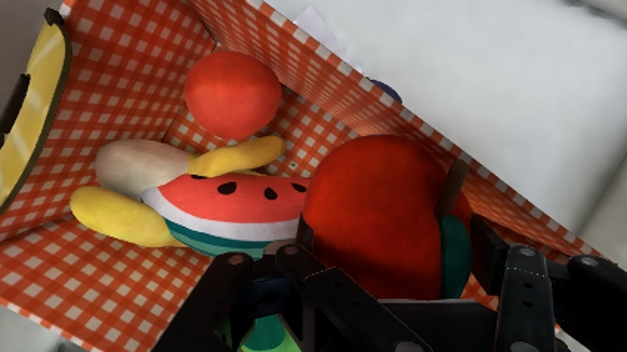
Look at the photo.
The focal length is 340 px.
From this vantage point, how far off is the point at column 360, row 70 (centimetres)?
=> 22.6
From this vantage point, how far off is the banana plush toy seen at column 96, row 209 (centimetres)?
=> 16.9
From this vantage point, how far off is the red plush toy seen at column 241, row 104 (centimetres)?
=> 17.5
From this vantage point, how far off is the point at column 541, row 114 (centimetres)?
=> 23.1
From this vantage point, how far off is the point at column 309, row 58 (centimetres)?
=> 14.0
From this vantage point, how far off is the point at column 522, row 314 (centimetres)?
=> 8.1
